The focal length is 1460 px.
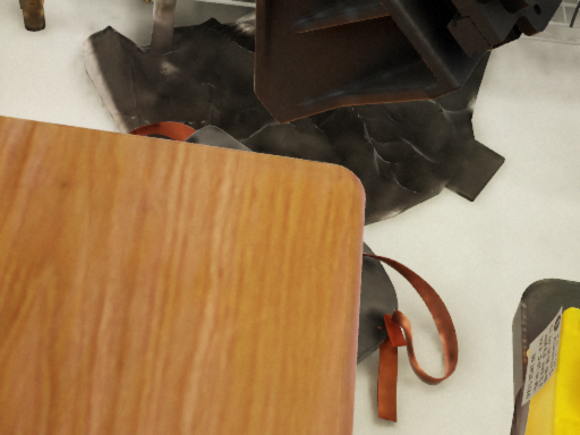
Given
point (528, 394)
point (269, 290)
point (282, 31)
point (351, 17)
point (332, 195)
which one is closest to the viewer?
point (351, 17)

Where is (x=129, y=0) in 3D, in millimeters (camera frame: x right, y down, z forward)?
(-202, -273, 1838)

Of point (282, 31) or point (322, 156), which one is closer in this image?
point (282, 31)

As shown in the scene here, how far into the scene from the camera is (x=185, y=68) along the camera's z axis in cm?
173.1

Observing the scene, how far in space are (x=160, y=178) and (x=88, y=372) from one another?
0.350 feet

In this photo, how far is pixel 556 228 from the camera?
1689 mm

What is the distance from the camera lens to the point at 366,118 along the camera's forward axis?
1689 mm

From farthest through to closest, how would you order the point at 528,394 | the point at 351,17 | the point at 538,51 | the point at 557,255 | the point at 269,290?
1. the point at 538,51
2. the point at 557,255
3. the point at 269,290
4. the point at 528,394
5. the point at 351,17

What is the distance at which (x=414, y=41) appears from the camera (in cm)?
32.6

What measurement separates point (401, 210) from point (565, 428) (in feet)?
3.730

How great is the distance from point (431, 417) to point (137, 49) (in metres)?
0.569

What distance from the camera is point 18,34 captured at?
1.772 metres

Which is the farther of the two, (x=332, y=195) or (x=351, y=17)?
(x=332, y=195)

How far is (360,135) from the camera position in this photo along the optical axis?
5.389 feet

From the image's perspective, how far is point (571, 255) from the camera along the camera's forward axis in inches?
65.55

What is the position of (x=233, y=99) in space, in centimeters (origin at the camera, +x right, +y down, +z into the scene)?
(-6.7, -14.1, 173.4)

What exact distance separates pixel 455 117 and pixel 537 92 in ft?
0.448

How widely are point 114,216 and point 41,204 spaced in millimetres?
32

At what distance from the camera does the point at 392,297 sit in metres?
1.496

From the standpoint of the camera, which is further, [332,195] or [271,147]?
[271,147]

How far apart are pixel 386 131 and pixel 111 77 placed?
0.328m

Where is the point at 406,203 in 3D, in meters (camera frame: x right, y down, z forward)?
(0.132, -0.016, 1.662)

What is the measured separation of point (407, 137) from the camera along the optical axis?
170.0 centimetres
